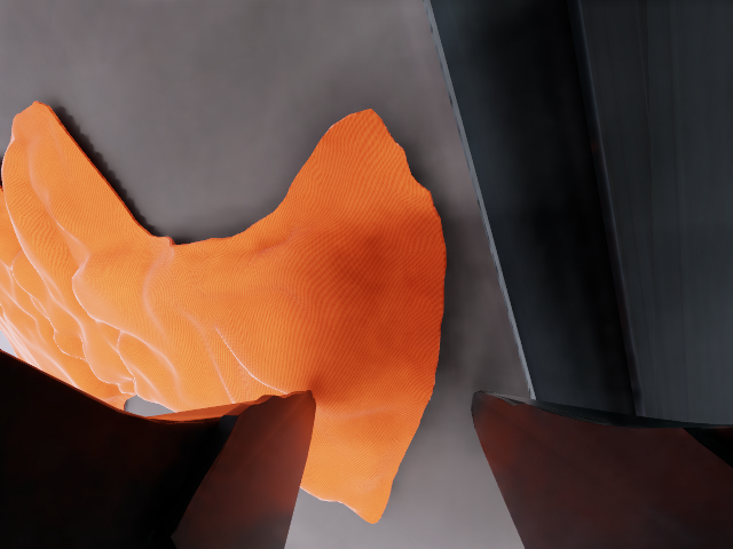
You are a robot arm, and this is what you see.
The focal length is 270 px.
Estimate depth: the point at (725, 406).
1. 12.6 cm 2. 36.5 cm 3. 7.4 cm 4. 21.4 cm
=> 3.
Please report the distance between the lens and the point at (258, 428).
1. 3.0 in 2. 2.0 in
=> 2.
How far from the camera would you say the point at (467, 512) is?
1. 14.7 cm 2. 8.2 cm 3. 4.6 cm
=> 1.
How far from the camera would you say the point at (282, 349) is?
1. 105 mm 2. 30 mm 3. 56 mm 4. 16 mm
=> 1.
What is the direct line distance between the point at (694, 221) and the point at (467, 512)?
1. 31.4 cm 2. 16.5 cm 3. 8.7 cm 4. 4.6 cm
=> 2.
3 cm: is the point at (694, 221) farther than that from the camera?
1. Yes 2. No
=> 1.
